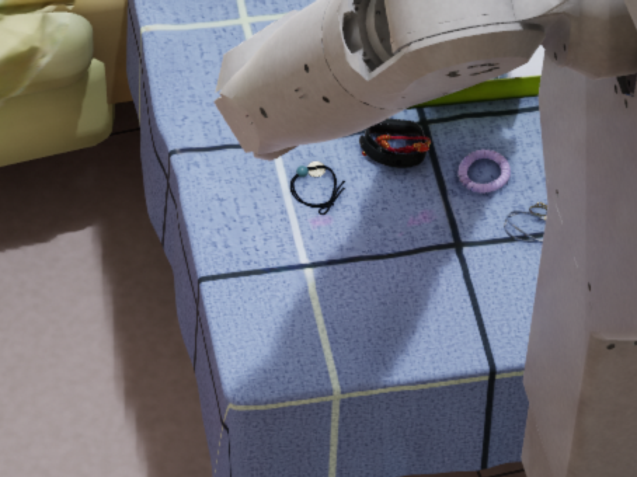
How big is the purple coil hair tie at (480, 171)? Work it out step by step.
Actual span ≈ 5.3 cm
Edge pixels: (459, 171), (510, 171)
Span in pixels = 510 - 459 = 51 px
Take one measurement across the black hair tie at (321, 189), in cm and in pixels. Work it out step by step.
Actual span ≈ 5.0 cm
Edge pixels: (296, 174), (336, 198)
Span in pixels = √((336 - 296)² + (198 - 174)²) = 47 px
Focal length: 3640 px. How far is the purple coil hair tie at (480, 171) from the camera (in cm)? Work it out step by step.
Distance = focal length × actual span / span in pixels = 3640 × 5.3 / 51 = 378.3 cm
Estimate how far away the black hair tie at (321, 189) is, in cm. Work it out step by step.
Distance = focal length × actual span / span in pixels = 3640 × 5.0 / 47 = 387.2 cm
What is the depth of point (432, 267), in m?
3.687
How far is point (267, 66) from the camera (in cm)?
304.3
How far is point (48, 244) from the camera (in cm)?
430.8
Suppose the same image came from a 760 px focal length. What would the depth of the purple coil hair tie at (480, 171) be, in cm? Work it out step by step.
Distance = focal length × actual span / span in pixels = 760 × 5.3 / 51 = 79.0 cm
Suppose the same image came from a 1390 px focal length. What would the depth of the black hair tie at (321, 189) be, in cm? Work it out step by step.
Distance = focal length × actual span / span in pixels = 1390 × 5.0 / 47 = 147.9 cm
